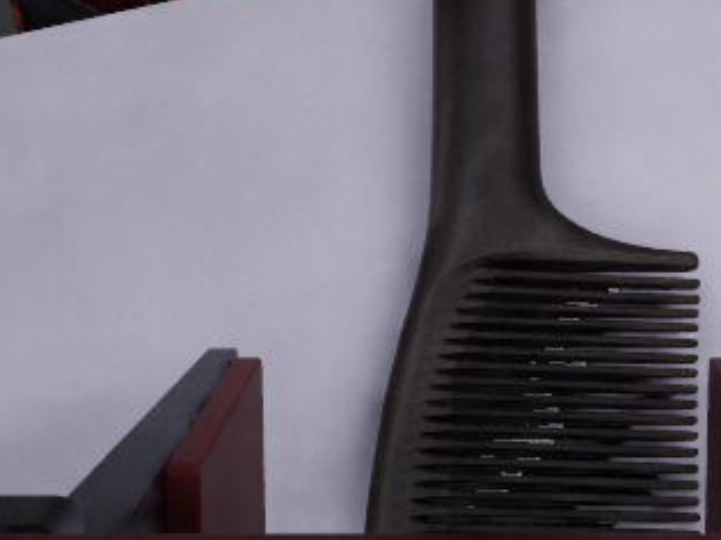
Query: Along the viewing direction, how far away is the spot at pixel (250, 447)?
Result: Its depth is about 17.5 centimetres.
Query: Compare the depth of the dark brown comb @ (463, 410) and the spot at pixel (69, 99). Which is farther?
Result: Probably the spot at pixel (69, 99).
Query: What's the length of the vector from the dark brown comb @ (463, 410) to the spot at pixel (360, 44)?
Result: Straight line: 8.0 centimetres.
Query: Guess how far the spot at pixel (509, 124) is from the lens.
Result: About 26.2 centimetres from the camera.
